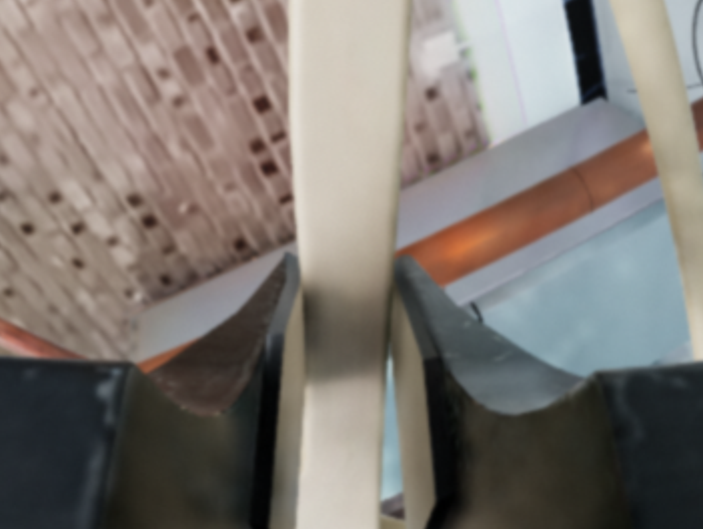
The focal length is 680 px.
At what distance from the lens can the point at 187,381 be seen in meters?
0.08

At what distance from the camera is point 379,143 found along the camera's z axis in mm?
99

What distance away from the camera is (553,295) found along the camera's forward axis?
1423 mm

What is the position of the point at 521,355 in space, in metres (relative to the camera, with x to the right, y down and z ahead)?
(0.023, 0.012, 0.088)

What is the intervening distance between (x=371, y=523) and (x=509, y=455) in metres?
0.15

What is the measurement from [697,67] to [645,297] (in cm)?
55.3

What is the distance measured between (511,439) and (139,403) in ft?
0.10

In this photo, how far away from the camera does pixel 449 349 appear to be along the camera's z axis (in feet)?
0.30

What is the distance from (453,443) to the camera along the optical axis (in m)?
0.08

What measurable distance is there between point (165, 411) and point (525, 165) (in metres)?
1.74

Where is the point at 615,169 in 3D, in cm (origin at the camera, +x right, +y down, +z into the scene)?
(16.1, -5.5, 38.6)

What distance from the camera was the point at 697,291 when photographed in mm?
131

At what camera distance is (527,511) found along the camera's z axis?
0.165 ft

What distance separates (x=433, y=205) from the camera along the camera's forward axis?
5.649 ft

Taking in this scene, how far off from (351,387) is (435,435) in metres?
0.06

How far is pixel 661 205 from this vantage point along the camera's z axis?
4.619ft

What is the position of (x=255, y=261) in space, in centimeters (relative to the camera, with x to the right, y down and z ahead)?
(-26.1, -0.7, 182.4)
